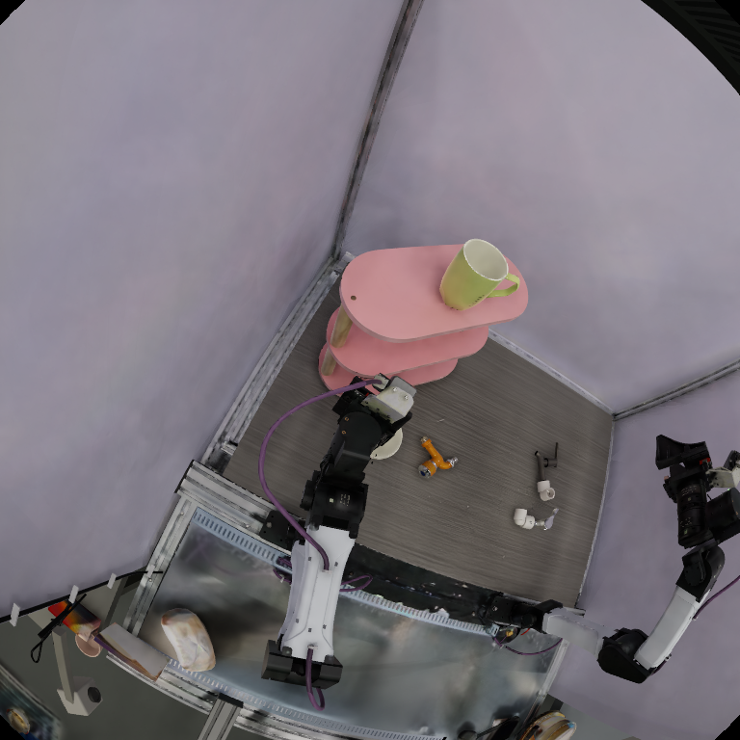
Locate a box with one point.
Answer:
(153,660)

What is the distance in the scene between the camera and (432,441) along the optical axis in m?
0.880

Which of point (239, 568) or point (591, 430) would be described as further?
point (591, 430)

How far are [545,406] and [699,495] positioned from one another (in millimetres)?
667

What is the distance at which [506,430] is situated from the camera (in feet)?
3.109

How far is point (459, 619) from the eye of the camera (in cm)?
71.1

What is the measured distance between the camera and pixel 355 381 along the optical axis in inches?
21.37

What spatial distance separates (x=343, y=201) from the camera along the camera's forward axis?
2.773ft

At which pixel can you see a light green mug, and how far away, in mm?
[485, 274], 564 mm

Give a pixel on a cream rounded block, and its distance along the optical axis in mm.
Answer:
[186, 621], 531 mm

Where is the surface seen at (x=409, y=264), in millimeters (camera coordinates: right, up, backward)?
(72, 189, -604)

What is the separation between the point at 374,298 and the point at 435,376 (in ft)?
1.375

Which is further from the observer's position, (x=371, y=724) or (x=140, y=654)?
(x=371, y=724)

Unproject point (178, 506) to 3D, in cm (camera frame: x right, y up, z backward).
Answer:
(-43.3, -30.9, -66.7)

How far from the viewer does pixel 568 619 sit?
0.547 m

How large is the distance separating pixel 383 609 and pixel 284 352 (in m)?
0.691

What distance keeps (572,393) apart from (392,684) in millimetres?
1053

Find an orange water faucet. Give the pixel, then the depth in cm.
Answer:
(433, 463), 82.0 cm

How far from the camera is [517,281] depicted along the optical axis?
1.704ft

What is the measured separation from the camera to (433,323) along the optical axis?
569 millimetres

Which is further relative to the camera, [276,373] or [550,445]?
[550,445]
